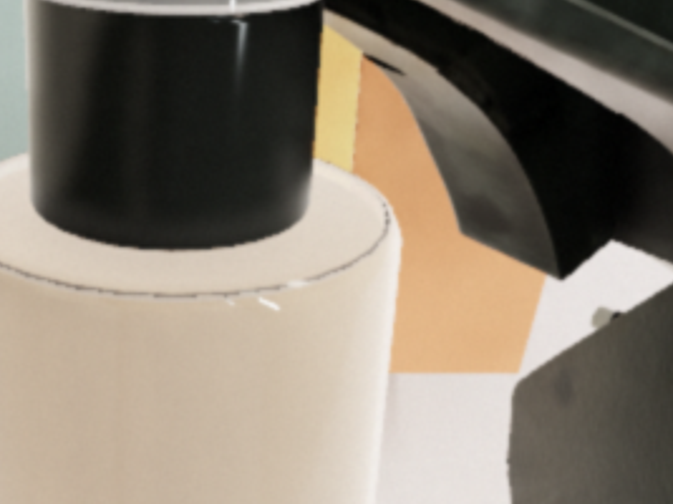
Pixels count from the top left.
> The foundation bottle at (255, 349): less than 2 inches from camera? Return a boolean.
False
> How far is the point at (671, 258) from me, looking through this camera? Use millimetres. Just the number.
159
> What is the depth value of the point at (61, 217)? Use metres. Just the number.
0.075
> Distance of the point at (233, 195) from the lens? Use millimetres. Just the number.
74
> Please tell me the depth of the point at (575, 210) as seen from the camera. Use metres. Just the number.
0.155
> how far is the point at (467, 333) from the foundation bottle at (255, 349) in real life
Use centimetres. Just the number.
35.7
